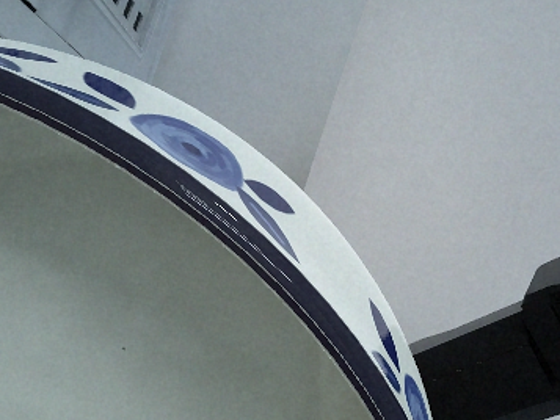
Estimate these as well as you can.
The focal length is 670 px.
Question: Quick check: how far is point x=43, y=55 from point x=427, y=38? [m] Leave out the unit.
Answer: 1.217

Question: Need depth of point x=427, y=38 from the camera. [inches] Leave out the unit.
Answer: 48.4

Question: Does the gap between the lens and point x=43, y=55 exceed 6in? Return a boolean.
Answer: False

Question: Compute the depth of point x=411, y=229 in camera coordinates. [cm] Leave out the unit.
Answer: 121.2

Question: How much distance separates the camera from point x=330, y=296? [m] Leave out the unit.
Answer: 0.074

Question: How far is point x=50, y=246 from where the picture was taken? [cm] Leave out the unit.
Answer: 15.2

